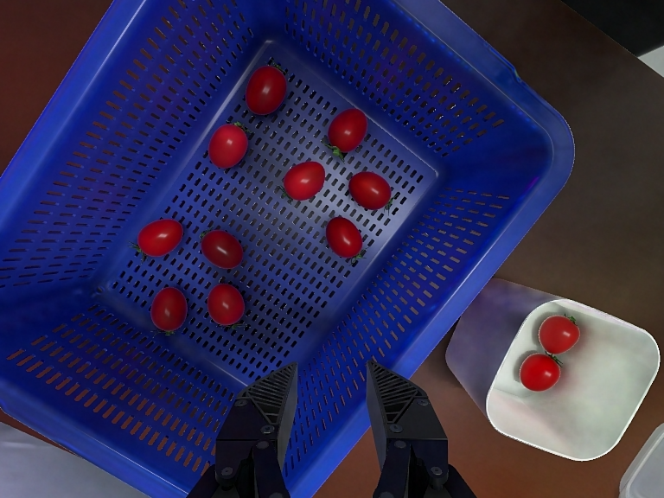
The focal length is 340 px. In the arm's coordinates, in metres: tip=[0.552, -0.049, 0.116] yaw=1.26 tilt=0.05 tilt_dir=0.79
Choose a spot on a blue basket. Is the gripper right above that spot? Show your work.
Blue basket: at (516, 166)
Spot straight below the gripper: (326, 318)
Gap right in the image ≈ 0.125 m
Gap up in the image ≈ 0.131 m
Image right, in the arm's axes = (cos(yaw), sin(yaw)) = (cos(1.26), sin(1.26)) = (0.306, 0.952)
Image up, in the arm's axes = (-sin(yaw), cos(yaw)) = (-0.952, 0.306)
Move = gap right × image right + gap up × image up = 0.125 × (0.306, 0.952) + 0.131 × (-0.952, 0.306) = (-0.086, 0.159) m
Goal = tip + move = (0.552, -0.049) + (-0.086, 0.159) = (0.466, 0.110) m
Distance to move = √((-0.086)² + 0.159²) = 0.181 m
Lined up (within 0.02 m)? 0.181 ≥ 0.02, so no
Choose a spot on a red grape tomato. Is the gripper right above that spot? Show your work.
Red grape tomato: at (232, 310)
Spot straight below the gripper: (326, 318)
Gap right in the image ≈ -0.080 m
Gap up in the image ≈ 0.017 m
Image right, in the arm's axes = (cos(yaw), sin(yaw)) = (cos(1.26), sin(1.26)) = (0.306, 0.952)
Image up, in the arm's axes = (-sin(yaw), cos(yaw)) = (-0.952, 0.306)
Move = gap right × image right + gap up × image up = -0.080 × (0.306, 0.952) + 0.017 × (-0.952, 0.306) = (-0.041, -0.071) m
Goal = tip + move = (0.552, -0.049) + (-0.041, -0.071) = (0.511, -0.120) m
Distance to move = √((-0.041)² + (-0.071)²) = 0.082 m
Lined up (within 0.02 m)? 0.082 ≥ 0.02, so no
